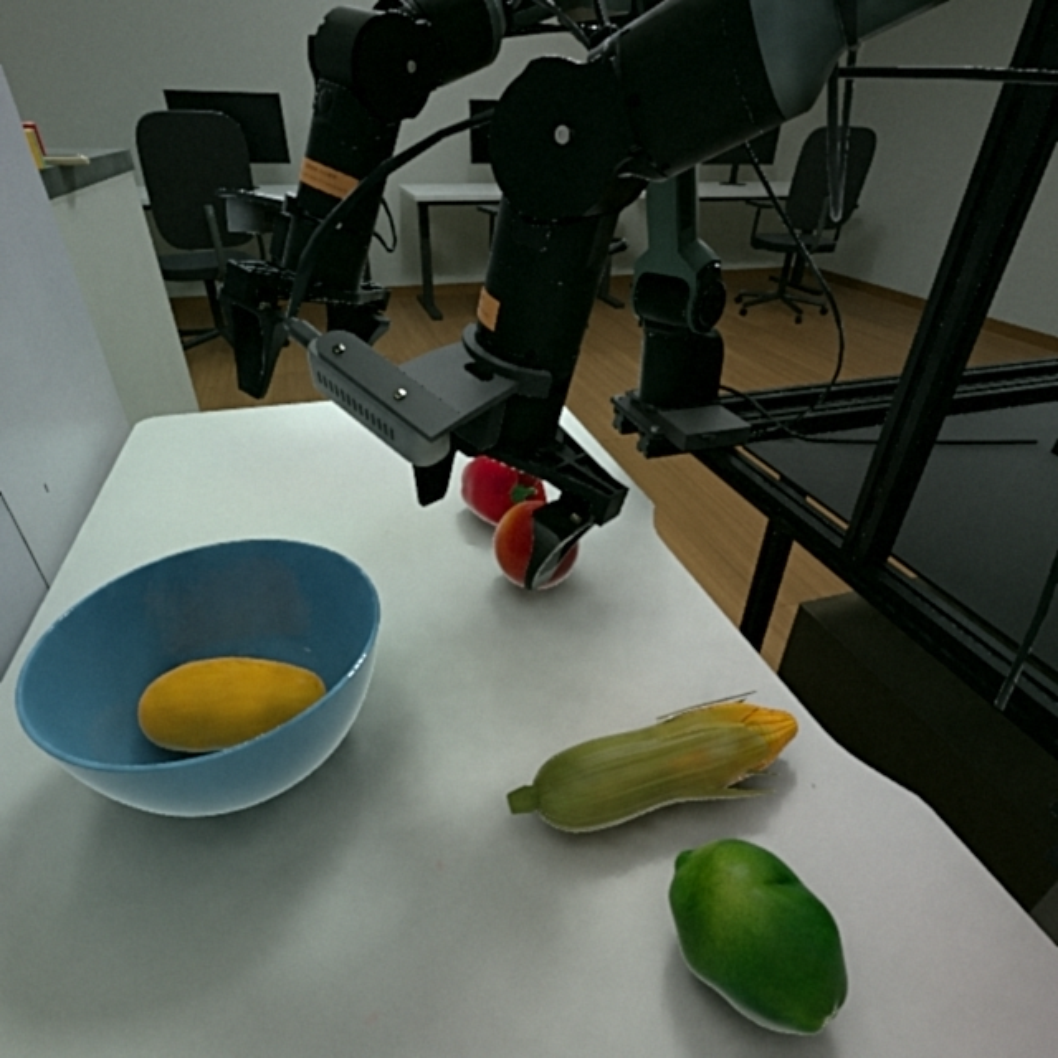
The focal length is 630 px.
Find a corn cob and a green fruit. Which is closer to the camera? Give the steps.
Corn cob: pixel (731, 751), depth ≈ 38.5 cm
Green fruit: pixel (744, 928), depth ≈ 28.3 cm
Comparison: 28.3 < 38.5
Closer to the camera: green fruit
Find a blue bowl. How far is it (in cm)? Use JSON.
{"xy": [303, 597], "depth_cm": 47.7}
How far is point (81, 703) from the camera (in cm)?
39.0
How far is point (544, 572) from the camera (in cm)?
39.3
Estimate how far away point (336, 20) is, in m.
0.402
